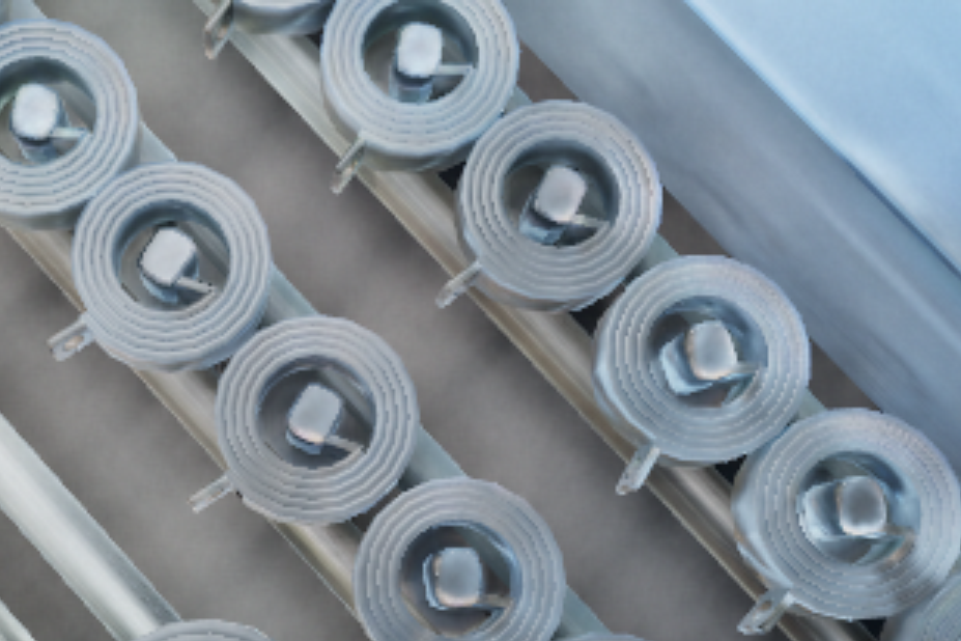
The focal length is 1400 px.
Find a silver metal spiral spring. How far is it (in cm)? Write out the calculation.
Position in the image: (209, 306)
Edge pixels: (150, 372), (180, 162)
Size in pixels = √((180 − 150)² + (372 − 162)²) = 212 px
Actual size ≈ 2.2 cm
Distance = focal length × actual size ÷ size in pixels = 1400 × 2.2 ÷ 212 = 14.5 cm
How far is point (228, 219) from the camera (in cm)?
14.6
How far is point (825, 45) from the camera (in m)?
0.138
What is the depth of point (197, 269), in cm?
15.1
